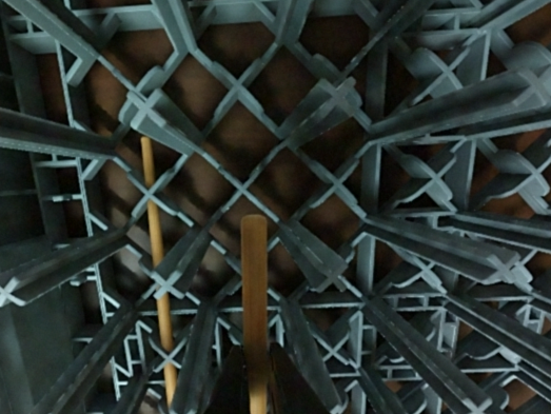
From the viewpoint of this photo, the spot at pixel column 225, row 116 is 0.16 m away.
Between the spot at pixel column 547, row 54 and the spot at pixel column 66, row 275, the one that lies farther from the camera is the spot at pixel column 547, row 54.
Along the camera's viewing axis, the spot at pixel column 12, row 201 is 0.13 m out.
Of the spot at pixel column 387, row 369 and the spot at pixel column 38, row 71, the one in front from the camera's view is the spot at pixel column 38, row 71.
